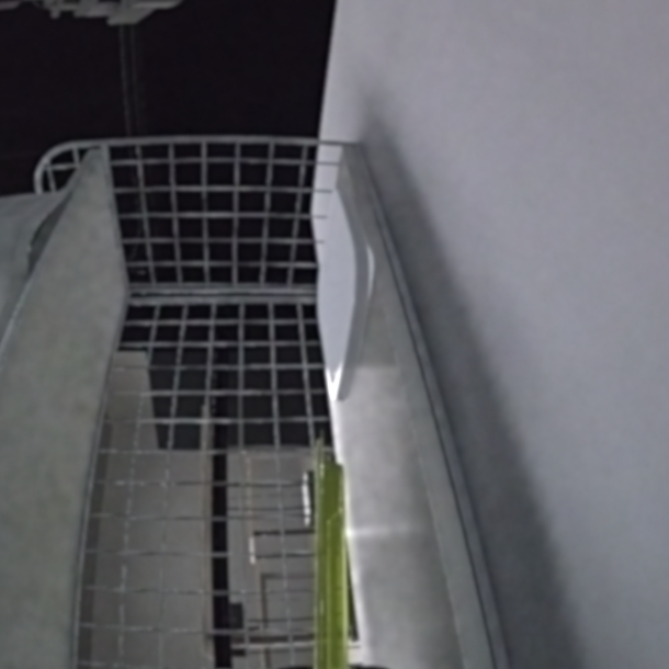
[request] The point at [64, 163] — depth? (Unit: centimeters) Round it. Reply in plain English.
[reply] It's roughly 119 cm from the lens.
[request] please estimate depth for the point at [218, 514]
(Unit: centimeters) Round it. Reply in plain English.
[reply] It's 102 cm away.
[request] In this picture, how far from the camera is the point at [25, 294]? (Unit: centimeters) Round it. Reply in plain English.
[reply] Maybe 20 cm.
